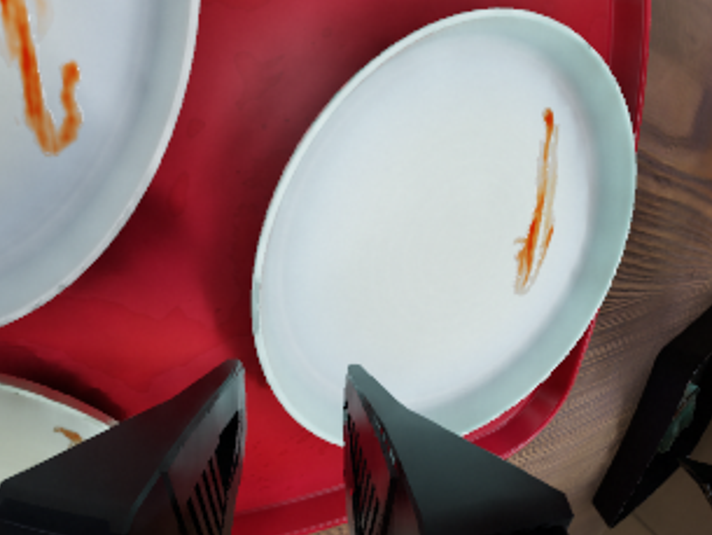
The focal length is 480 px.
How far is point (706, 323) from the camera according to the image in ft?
1.236

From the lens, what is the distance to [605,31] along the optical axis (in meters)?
0.183

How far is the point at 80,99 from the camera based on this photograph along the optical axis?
0.104m

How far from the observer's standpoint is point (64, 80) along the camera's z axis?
0.099m

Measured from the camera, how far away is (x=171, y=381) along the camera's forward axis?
164mm

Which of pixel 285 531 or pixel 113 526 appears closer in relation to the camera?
pixel 113 526

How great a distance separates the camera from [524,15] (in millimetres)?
134

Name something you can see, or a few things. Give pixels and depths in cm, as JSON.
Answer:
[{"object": "plate", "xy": [444, 150], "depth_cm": 16.6}]

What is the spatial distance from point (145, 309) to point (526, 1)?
0.592ft

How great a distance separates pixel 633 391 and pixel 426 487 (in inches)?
16.26

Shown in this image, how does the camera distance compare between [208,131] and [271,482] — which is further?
[271,482]

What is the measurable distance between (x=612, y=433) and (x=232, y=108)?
17.65 inches

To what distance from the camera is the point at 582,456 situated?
1.279ft

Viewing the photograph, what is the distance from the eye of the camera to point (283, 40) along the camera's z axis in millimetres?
128

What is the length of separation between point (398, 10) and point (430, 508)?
14.1 centimetres

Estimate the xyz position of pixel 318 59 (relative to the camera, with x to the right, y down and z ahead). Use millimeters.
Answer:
(-11, -63, 135)

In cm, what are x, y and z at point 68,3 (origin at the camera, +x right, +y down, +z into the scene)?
(-7.0, -6.3, 8.9)
